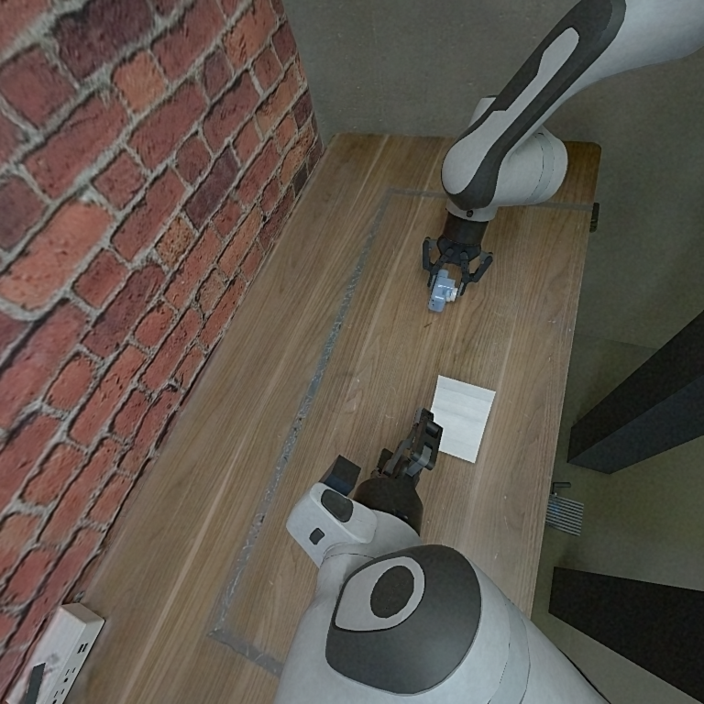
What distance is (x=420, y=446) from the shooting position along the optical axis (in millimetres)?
391

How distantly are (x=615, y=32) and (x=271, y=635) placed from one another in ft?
2.898

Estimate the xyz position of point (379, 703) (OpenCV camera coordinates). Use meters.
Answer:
(0.015, 0.191, 0.207)

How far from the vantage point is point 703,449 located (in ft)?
4.472

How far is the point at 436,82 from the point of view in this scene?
967 mm

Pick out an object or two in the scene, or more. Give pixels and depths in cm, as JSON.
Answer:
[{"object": "white box", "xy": [52, 659], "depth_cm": 62.3}, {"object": "folded paper", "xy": [473, 401], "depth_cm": 69.6}]

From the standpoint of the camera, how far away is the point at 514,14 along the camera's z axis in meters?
0.799

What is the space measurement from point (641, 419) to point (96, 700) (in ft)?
4.044

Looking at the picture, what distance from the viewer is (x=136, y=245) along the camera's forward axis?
2.130 ft

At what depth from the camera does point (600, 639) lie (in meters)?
0.849

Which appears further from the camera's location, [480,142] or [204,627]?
[204,627]

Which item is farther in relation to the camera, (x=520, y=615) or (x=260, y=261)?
(x=260, y=261)

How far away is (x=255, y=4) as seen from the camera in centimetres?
76.5

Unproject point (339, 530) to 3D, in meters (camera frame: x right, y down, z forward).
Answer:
(-0.011, 0.153, 0.326)

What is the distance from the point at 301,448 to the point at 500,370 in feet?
1.375

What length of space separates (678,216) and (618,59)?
0.940m

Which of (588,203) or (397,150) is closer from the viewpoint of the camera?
(588,203)

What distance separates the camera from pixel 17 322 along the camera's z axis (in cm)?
51.9
